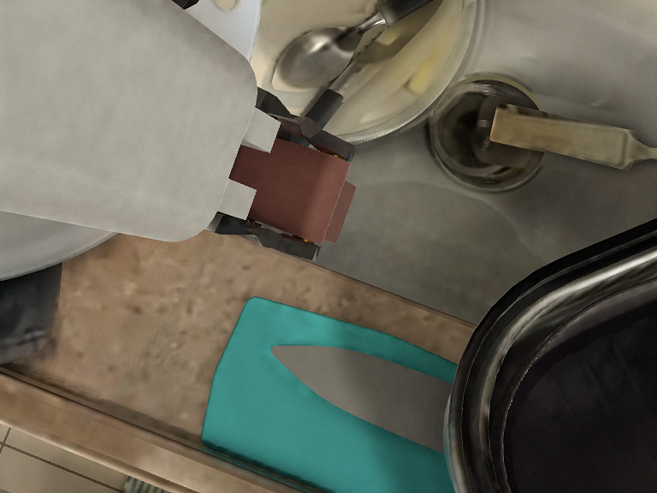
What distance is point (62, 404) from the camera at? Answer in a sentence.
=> It's roughly 40.2 cm from the lens.
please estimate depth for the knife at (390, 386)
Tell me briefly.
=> 42.2 cm.
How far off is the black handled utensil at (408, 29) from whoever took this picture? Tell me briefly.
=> 56.8 cm.
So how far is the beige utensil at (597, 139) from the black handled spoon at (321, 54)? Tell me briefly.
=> 20.5 cm
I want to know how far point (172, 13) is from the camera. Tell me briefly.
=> Around 13.4 cm.
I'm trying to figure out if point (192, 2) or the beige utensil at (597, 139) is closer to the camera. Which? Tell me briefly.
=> Point (192, 2), it seems.
